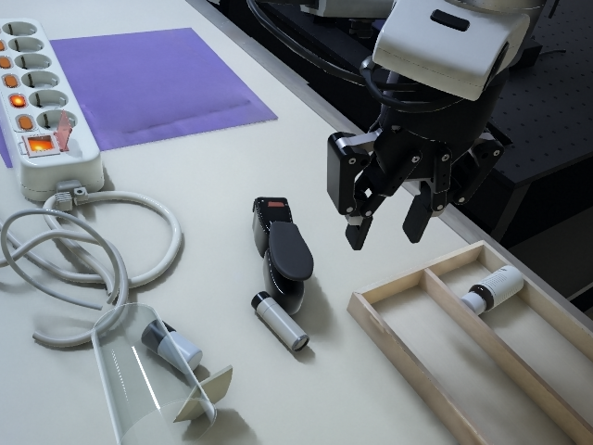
Q: From this vantage point, how far off is the white power strip at (25, 73) in cm? Leave out the unit.
A: 72.0
Q: From the camera, how far is pixel (539, 261) in cm? Leave out the unit.
A: 119.0
Q: Depth to the clear container at (139, 352), please. Use cm. Leave out the unit.
A: 43.9
